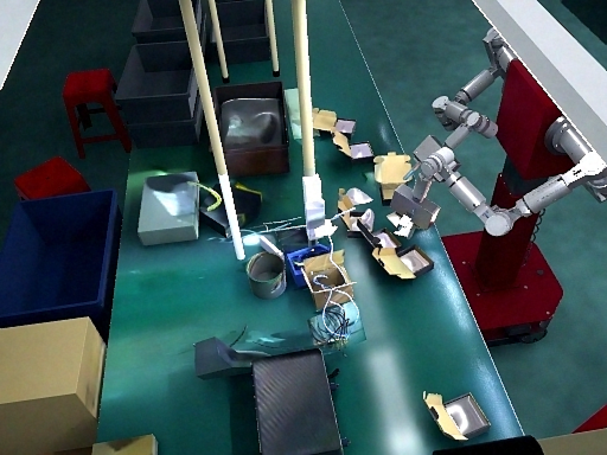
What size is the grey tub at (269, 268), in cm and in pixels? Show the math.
Actual size ≈ 15.7 cm
Edges: (263, 252), (267, 299)
Size in the image = √((267 - 263)² + (299 - 252)²) = 47 px
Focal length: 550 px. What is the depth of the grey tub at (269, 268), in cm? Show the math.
Depth = focal length × actual size / size in the image = 550 × 15.7 / 47 = 183.7 cm
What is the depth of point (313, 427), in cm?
138.9
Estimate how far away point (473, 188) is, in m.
1.59
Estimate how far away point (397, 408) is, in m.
1.56
